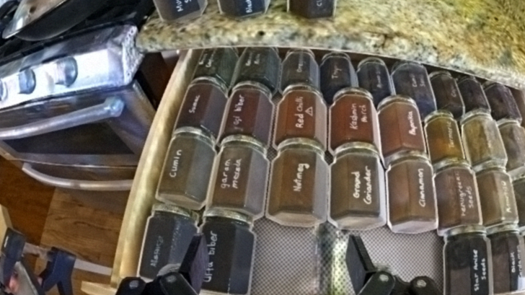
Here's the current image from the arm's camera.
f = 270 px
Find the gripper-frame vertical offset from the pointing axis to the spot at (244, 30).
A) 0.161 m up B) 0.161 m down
A
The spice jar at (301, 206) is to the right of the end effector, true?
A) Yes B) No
A
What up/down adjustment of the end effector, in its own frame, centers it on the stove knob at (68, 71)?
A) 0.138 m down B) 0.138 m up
B
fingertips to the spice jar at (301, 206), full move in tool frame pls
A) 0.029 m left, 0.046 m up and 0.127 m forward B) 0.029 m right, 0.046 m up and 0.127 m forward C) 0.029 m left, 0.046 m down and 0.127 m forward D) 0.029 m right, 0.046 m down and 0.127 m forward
D
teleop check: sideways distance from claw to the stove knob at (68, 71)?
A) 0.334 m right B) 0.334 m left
B
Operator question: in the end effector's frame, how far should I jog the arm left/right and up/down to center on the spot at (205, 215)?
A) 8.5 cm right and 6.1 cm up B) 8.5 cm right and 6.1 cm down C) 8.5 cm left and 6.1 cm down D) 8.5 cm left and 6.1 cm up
C
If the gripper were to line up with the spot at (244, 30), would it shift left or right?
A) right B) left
B
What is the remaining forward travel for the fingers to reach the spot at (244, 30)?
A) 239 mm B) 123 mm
A
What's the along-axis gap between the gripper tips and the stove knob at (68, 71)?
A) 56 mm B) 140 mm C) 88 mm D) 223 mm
D
